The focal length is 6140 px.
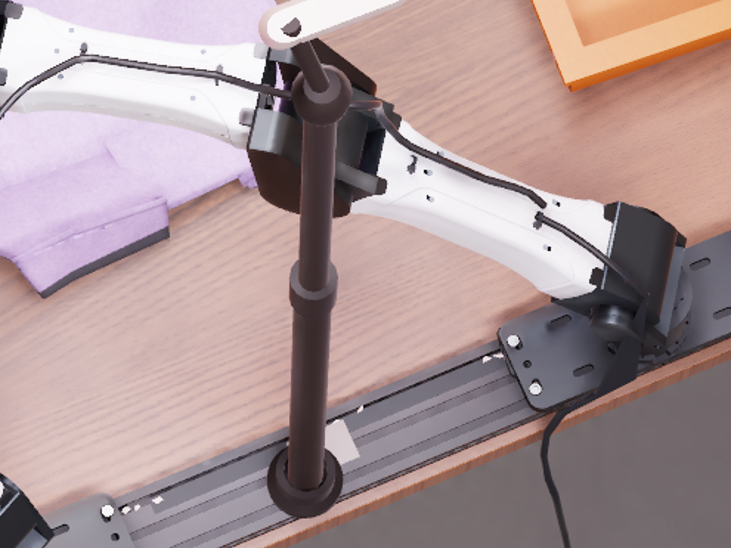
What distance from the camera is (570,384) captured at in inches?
172.80

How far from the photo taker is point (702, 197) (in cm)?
447.0

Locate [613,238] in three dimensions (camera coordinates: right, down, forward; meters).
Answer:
(0.172, -0.025, 4.267)

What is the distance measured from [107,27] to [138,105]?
1.215 feet

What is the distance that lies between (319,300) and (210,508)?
0.481 m

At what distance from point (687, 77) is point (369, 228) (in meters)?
0.261

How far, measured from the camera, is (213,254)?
174.98 inches

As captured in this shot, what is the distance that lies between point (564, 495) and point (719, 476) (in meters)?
0.132

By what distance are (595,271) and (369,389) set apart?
240 millimetres

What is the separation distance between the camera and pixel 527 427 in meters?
4.413

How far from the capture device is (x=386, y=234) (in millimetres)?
4454

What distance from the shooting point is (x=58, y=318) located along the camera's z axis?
4.426m

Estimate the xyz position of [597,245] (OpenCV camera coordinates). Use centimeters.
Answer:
(16.1, -1.9, 426.4)

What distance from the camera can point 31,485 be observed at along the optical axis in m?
4.388

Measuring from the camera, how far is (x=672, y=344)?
14.408 ft

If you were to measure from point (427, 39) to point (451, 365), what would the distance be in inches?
10.06

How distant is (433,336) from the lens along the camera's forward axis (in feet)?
14.539

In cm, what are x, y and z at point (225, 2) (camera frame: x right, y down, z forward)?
(-10.3, -19.9, 448.8)
